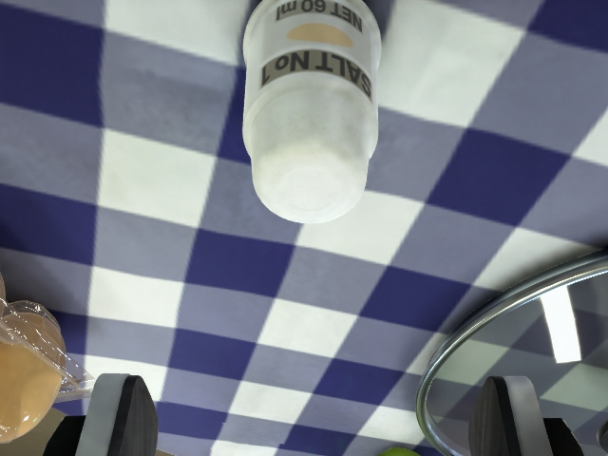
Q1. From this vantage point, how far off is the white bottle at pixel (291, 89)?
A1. The camera's distance to the white bottle at pixel (291, 89) comes out to 15.0 cm.

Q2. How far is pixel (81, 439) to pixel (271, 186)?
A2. The distance from pixel (81, 439) to pixel (271, 186) is 7.4 cm.

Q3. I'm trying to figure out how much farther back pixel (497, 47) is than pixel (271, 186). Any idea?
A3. The distance from the camera to pixel (497, 47) exceeds that to pixel (271, 186) by 5.0 cm.

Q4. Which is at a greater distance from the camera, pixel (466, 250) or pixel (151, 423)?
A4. Of pixel (466, 250) and pixel (151, 423), the one sitting further away is pixel (466, 250).

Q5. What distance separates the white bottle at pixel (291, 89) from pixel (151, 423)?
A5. A string stretched from the white bottle at pixel (291, 89) to pixel (151, 423) would measure 8.5 cm.

